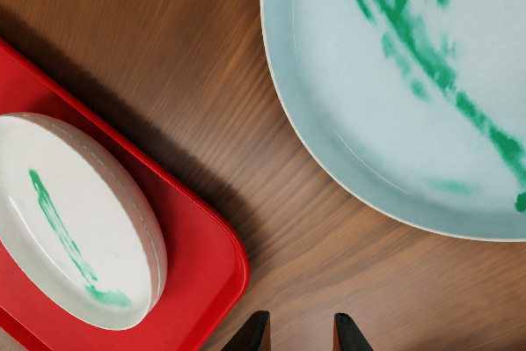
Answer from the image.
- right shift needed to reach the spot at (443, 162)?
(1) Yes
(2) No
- 1
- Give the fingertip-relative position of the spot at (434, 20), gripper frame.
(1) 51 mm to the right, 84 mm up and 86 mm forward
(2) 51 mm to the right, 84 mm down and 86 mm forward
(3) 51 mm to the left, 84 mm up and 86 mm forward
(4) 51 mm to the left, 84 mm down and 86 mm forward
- 1
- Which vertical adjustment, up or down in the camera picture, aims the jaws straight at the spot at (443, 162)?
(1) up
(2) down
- 1
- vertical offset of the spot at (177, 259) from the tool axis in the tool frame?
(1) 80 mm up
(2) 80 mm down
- 2
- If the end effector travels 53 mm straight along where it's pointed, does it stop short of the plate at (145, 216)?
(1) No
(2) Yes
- 2
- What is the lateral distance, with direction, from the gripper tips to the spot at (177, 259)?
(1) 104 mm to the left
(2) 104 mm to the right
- 1
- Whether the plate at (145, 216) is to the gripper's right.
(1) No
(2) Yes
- 1
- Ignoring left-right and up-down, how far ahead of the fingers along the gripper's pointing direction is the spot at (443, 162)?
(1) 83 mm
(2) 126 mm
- 1
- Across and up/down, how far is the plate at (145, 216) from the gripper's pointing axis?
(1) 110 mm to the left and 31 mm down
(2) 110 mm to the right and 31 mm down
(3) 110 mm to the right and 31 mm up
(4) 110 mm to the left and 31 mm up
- 1
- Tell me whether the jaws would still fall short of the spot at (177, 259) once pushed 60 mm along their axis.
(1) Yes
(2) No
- 1
